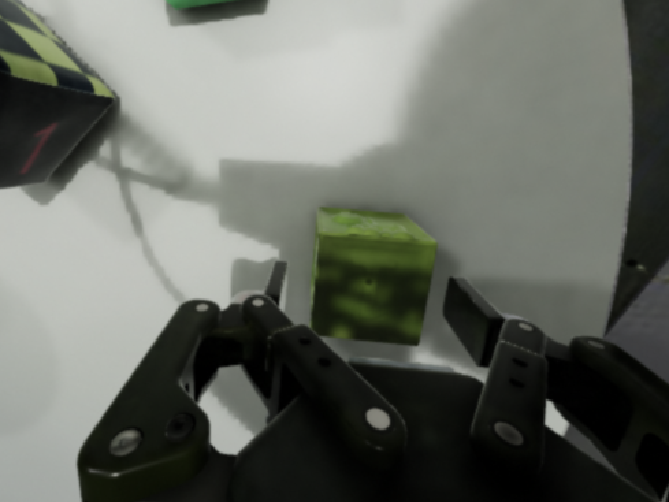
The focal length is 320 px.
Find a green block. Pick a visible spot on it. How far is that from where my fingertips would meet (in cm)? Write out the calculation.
Where the fingertips would meet: pixel (364, 279), depth ≈ 16.6 cm
Green block: pixel (386, 298), depth ≈ 15.1 cm
Forward = object depth - fingertip depth = 15.1 - 16.6 = -1.5 cm
Right of the fingertips ≈ 0.8 cm
Down from the fingertips ≈ 0.7 cm
Total distance = √(forward² + right² + down²) = √((-1.5)² + 0.8² + 0.7²) = 1.8 cm
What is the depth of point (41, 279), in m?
0.220
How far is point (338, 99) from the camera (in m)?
0.180
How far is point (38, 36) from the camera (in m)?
0.155
